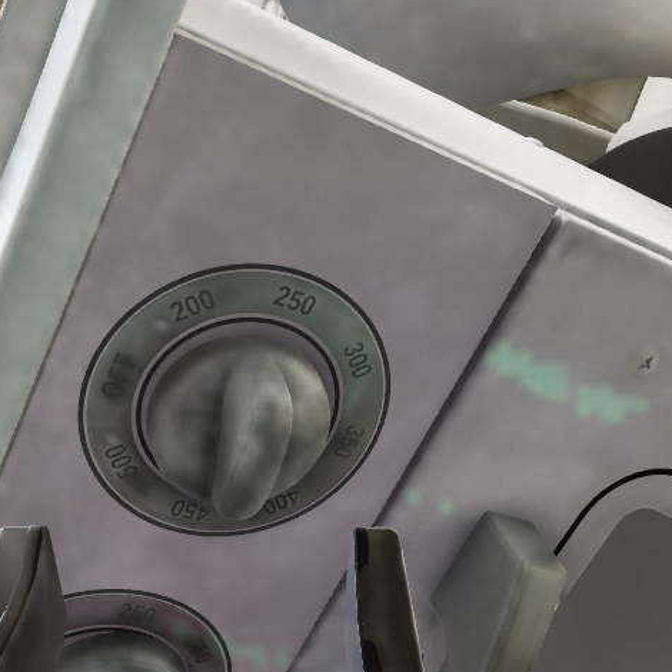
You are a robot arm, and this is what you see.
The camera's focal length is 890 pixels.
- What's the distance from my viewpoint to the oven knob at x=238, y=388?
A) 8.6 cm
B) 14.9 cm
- B
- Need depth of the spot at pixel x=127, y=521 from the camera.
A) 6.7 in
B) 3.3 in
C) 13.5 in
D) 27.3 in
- A
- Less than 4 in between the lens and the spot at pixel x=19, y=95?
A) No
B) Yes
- A
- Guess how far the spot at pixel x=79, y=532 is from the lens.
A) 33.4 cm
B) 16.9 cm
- B
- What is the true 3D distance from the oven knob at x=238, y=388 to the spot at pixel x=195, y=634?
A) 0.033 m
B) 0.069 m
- B
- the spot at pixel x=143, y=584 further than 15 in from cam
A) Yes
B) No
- B
